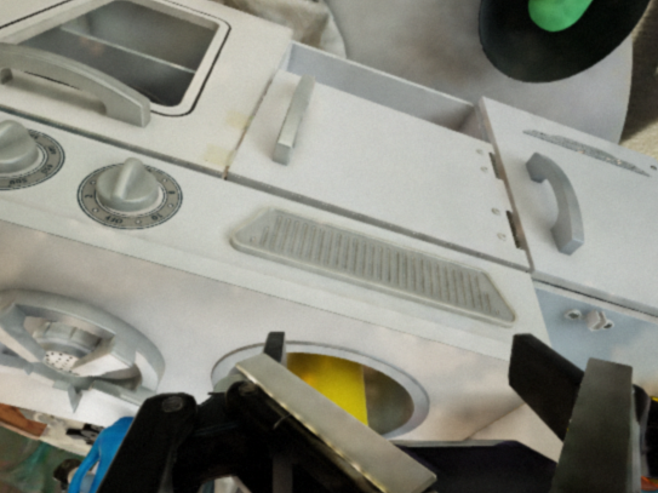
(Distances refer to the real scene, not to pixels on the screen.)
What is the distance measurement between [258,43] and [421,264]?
1.019ft

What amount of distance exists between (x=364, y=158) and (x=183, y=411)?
0.285 m

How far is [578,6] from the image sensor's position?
44.9cm

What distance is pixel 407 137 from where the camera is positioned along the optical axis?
0.400 m

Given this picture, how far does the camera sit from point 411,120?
0.427 metres

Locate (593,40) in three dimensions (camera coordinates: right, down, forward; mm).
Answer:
(311, -243, 496)

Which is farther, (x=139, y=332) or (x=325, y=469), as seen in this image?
(x=139, y=332)

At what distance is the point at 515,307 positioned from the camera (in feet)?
0.944

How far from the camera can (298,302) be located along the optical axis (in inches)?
9.06

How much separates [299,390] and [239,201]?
20.0 centimetres

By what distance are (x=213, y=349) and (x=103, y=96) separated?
18.9 cm

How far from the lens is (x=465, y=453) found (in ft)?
0.297

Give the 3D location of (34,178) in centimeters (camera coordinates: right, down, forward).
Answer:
(-17.3, -4.0, 23.8)

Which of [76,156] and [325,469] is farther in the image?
[76,156]

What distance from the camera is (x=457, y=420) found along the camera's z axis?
31.2 cm

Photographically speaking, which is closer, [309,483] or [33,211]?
[309,483]

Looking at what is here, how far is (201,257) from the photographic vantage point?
9.07 inches
